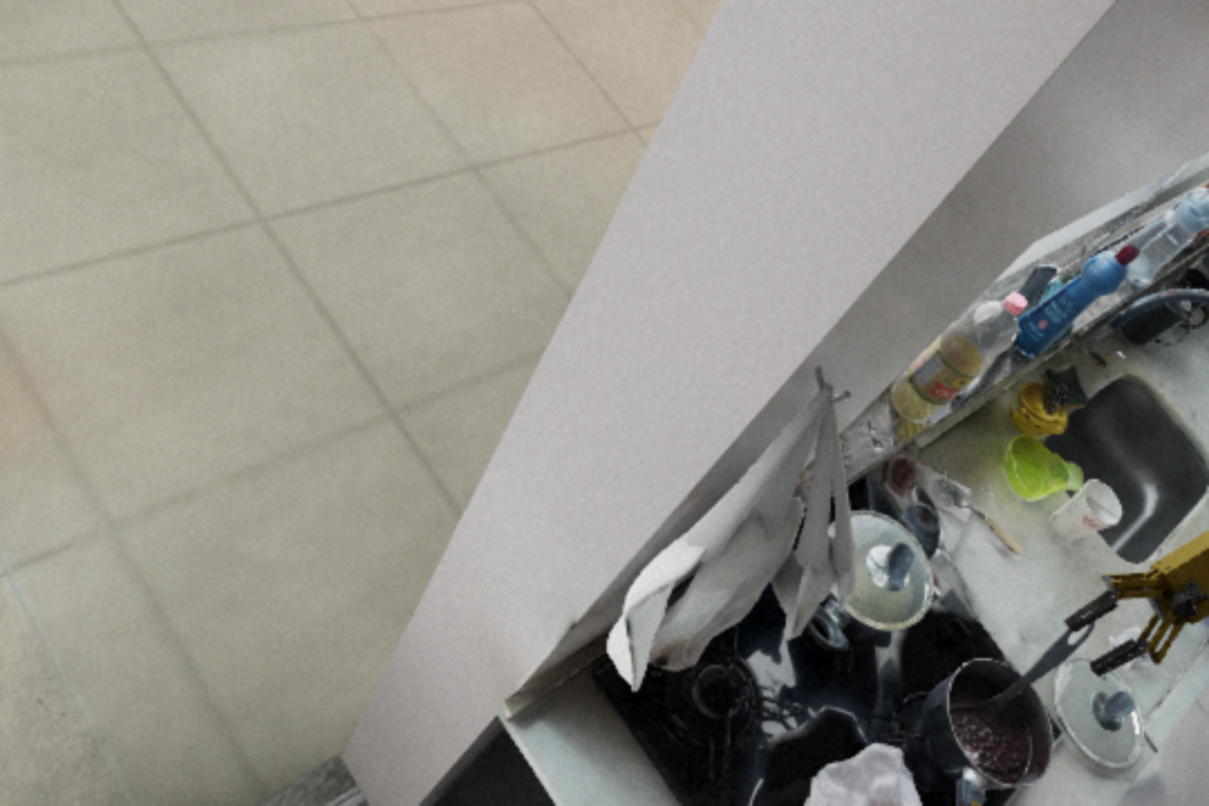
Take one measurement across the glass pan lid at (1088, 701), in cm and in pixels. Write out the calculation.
Actual size ≈ 17.1 cm
Edges: (1058, 671), (1140, 754)
Size in pixels = √((1140 - 1058)² + (754 - 671)²) = 117 px
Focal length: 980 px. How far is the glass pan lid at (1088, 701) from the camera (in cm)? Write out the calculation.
Distance from the camera = focal length · actual size / size in pixels = 980 · 17.1 / 117 = 143.2 cm
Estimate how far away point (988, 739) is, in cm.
130.0
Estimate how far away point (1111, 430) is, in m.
2.158
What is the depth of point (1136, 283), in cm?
194.7
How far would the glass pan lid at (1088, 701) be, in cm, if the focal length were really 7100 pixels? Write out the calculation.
Distance from the camera = focal length · actual size / size in pixels = 7100 · 17.1 / 117 = 1037.7 cm
